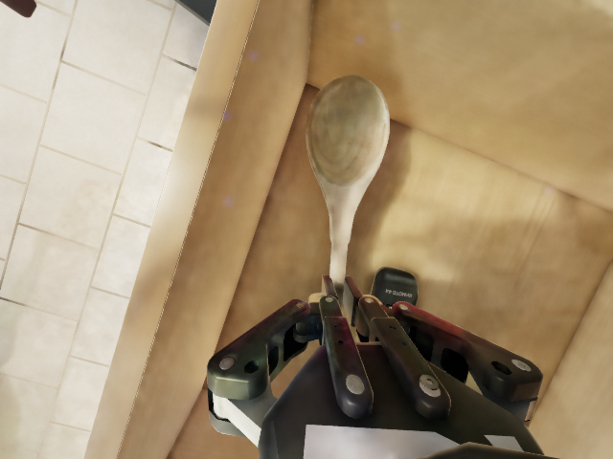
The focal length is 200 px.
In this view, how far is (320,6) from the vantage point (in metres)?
0.113

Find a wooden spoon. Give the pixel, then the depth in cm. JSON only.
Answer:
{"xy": [356, 106], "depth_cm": 13.5}

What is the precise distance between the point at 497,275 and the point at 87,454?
0.319m

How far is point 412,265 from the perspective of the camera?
209 mm

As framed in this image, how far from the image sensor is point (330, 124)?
0.138 meters

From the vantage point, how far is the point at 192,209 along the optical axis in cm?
6.2

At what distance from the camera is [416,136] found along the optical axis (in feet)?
0.641

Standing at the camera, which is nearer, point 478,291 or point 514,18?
point 514,18

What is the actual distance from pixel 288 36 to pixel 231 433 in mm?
168

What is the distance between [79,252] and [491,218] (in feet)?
4.035

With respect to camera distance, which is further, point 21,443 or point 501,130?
point 21,443

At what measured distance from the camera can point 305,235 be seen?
0.200m

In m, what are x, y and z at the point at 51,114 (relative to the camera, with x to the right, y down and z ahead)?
(-0.932, -0.422, 0.729)

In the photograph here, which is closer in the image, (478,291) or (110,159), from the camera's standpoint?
(478,291)

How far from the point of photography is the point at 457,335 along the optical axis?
9.4cm

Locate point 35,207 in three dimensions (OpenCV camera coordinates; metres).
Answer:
(-1.028, -0.082, 0.758)

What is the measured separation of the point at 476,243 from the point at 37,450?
1.750 metres

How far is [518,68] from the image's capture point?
0.108m
